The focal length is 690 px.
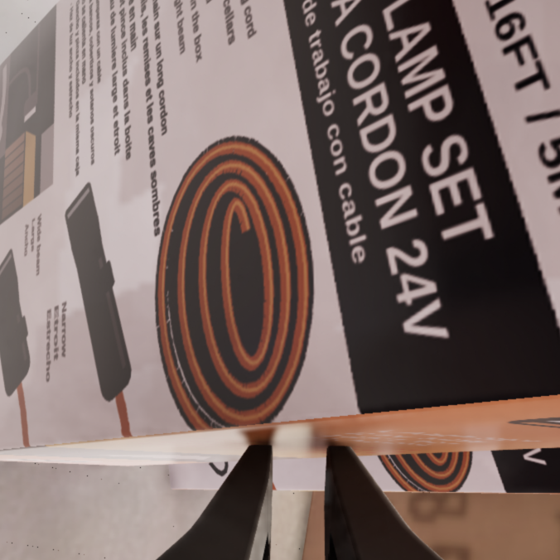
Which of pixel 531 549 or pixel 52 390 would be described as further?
pixel 531 549

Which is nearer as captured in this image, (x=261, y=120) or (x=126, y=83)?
(x=261, y=120)

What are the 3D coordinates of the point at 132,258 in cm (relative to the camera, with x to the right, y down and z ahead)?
(-2.3, -0.3, 10.9)

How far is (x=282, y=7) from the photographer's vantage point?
0.304 ft

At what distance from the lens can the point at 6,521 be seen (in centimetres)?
21.1

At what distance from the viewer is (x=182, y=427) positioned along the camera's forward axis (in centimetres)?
9.0

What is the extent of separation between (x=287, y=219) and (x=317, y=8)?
0.027 meters

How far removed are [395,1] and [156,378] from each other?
57mm

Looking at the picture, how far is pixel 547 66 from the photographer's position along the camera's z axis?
0.199 ft

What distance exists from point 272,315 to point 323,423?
0.014 m

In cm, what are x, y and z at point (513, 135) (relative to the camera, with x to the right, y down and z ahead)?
(2.1, -1.3, 6.2)

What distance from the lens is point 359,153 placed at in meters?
0.076

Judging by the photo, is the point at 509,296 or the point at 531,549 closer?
the point at 509,296

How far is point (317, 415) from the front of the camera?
0.072m

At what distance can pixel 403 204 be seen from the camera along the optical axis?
6.9cm

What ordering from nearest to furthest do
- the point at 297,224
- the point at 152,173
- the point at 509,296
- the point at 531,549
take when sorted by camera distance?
the point at 509,296
the point at 297,224
the point at 152,173
the point at 531,549

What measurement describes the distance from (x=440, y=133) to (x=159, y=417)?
0.053 meters

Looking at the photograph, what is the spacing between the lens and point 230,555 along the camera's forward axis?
2.88 inches

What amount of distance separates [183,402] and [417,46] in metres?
0.052

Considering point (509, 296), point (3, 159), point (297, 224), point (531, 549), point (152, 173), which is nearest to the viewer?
point (509, 296)

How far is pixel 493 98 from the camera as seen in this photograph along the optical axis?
64mm

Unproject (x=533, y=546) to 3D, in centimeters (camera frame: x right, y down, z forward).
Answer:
(8.0, 8.4, 21.6)

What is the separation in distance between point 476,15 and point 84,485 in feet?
0.674
